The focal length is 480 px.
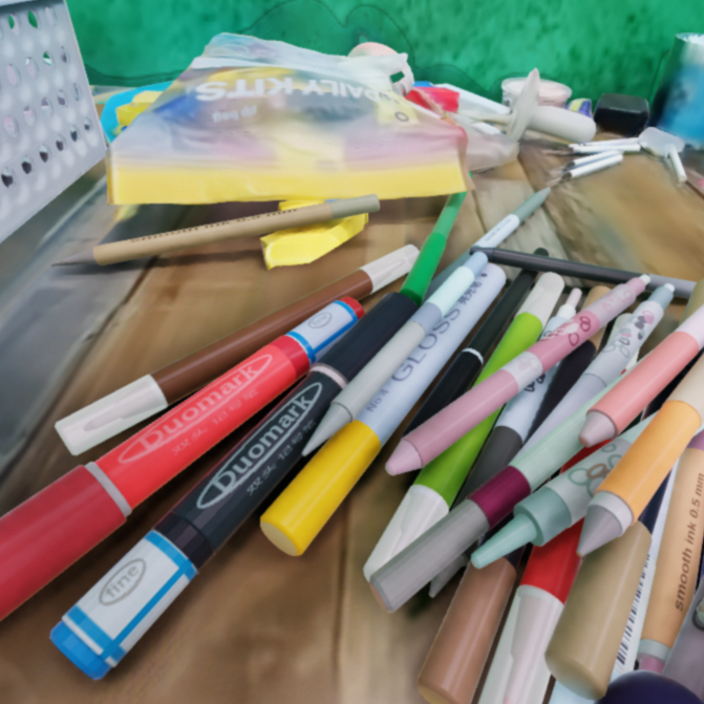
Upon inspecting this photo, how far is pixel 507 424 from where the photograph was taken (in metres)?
0.15

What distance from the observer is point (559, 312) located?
0.20 metres

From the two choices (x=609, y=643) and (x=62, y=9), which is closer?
(x=609, y=643)

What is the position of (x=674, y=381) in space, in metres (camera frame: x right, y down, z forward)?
(0.104, 0.009, 0.144)

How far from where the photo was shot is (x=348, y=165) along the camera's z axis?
261mm

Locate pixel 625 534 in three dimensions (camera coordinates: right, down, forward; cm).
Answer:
(6.5, 4.3, 11.1)

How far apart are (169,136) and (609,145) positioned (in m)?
0.31

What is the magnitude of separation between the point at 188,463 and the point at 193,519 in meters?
0.03

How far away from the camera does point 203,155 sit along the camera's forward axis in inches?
9.65

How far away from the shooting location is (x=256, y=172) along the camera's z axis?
0.818 ft

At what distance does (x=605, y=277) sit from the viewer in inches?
8.16

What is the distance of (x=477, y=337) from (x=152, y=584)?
128 mm

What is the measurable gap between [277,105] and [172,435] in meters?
0.19

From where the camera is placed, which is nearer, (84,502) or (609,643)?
(609,643)

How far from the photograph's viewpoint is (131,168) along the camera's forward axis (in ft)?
0.76

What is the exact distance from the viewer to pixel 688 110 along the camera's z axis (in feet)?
1.11

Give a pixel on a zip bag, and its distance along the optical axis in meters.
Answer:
[186, 143], 0.248 meters

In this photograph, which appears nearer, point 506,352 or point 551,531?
point 551,531
